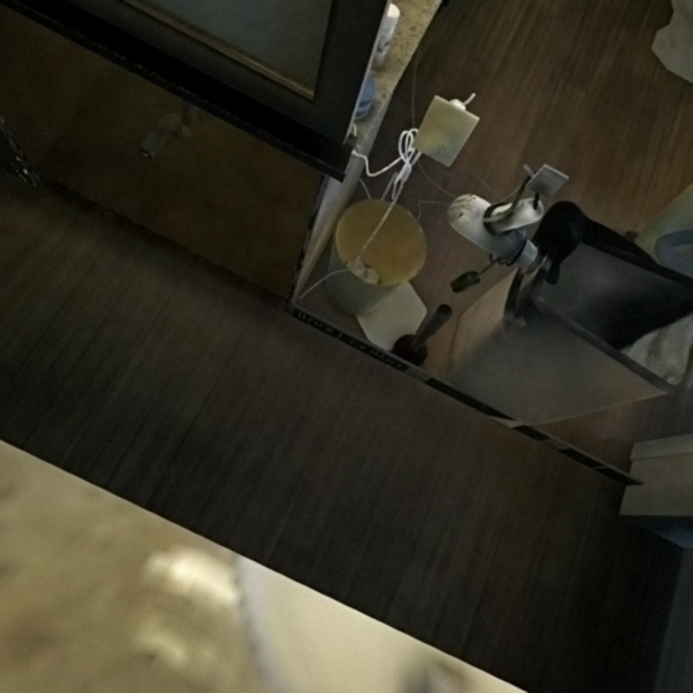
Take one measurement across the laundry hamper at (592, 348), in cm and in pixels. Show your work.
Physical span ≈ 53.0 cm
Edge pixels: (494, 285), (664, 394)
Span in pixels = sqrt((664 - 494)^2 + (394 - 285)^2) = 202 px
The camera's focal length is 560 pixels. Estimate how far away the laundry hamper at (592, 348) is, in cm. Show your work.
Depth = focal length * physical span / span in pixels = 560 * 53.0 / 202 = 146.9 cm
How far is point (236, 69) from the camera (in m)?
0.888
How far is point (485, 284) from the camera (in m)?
1.964
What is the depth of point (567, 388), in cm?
143.8
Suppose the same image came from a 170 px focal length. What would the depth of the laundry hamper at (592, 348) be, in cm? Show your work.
Depth = focal length * physical span / span in pixels = 170 * 53.0 / 202 = 44.6 cm
